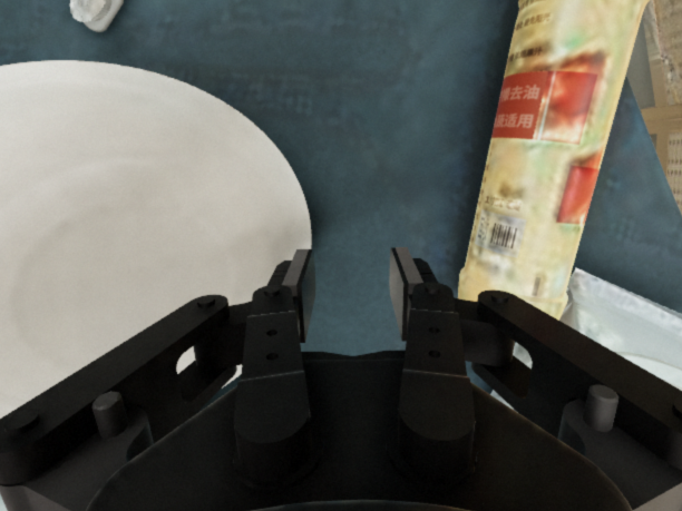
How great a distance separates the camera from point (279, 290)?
116 mm

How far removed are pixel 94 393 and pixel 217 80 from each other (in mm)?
201

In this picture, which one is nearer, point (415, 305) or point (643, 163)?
point (415, 305)

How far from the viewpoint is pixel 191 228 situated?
186mm

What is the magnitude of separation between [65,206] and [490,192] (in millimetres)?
200

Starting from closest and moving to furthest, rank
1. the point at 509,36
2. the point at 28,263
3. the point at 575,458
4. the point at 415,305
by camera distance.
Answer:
the point at 575,458
the point at 415,305
the point at 28,263
the point at 509,36

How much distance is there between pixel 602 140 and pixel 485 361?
13.8 centimetres

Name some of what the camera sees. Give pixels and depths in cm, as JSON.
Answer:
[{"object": "yellow bottle", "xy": [581, 57], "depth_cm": 16.5}, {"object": "white brush", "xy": [95, 9], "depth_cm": 20.3}]

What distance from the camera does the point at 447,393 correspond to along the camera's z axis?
65mm

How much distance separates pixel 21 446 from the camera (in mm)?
68

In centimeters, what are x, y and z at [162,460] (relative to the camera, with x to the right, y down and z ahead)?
(-3.0, 3.4, 6.5)

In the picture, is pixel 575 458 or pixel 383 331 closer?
pixel 575 458

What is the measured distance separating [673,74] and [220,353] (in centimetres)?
110.7

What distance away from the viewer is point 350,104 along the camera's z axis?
0.746ft

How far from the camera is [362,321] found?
26.8cm

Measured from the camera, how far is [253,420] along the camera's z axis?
61mm

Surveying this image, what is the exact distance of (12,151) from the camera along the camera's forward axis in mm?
146

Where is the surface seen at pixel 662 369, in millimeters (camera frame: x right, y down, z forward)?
(168, 59, 198)
